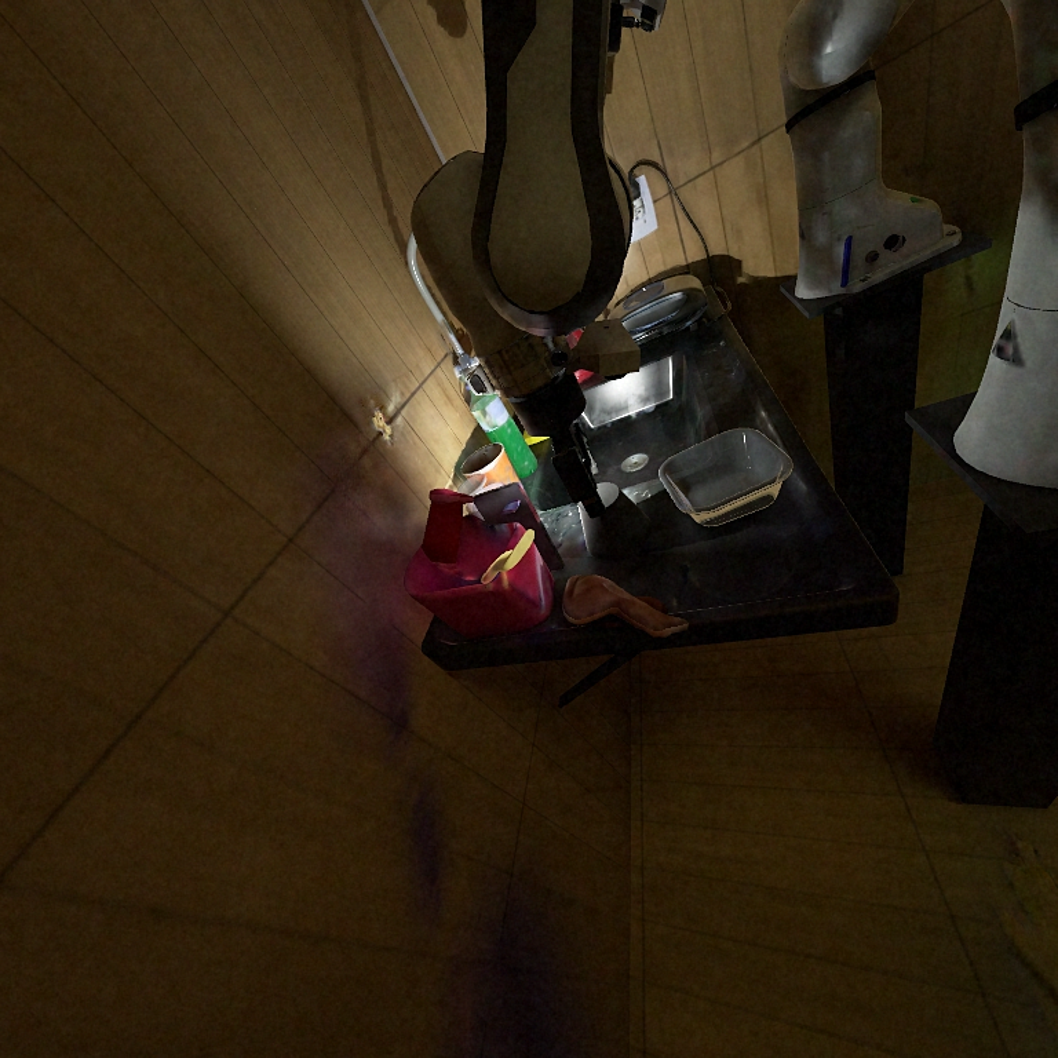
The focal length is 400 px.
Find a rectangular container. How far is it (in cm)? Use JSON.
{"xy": [710, 489], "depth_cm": 52.8}
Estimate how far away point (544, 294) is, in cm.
24.8
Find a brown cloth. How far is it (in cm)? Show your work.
Pixel: (598, 591)
Edge pixels: (562, 596), (668, 613)
Apparent span = √((668 - 562)² + (613 - 596)²) = 107 px
Physical span ≈ 11.3 cm
Distance = focal length · physical span / apparent span = 400 · 11.3 / 107 = 42.2 cm
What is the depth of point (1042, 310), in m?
0.28
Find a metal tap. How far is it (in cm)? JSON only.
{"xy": [466, 358], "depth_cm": 77.2}
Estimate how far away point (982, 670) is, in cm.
56.9
